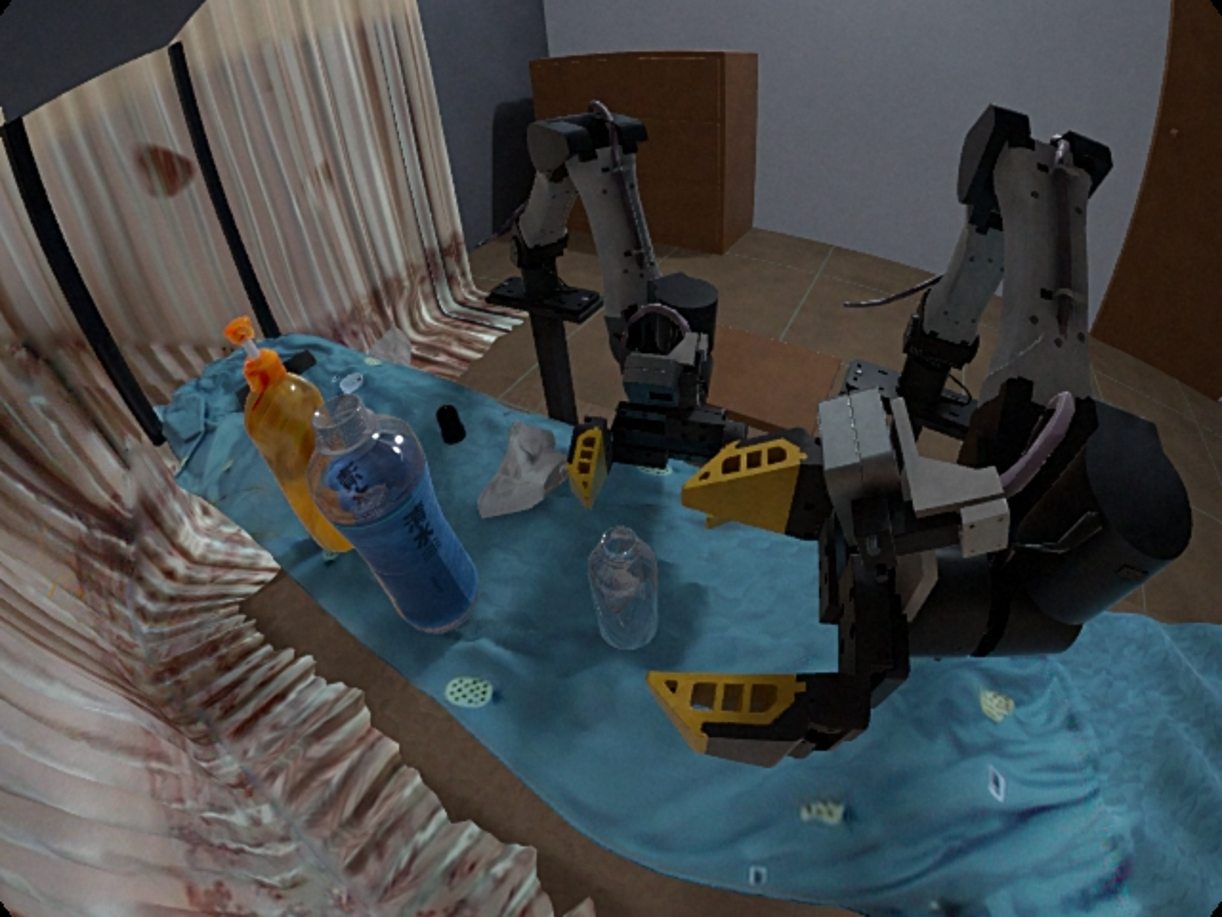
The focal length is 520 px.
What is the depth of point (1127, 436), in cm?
12.4
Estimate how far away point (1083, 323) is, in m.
0.196
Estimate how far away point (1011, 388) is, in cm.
20.9
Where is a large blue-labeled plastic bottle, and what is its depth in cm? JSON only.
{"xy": [400, 518], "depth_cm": 33.4}
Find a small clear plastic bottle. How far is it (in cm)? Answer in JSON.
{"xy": [636, 591], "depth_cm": 36.1}
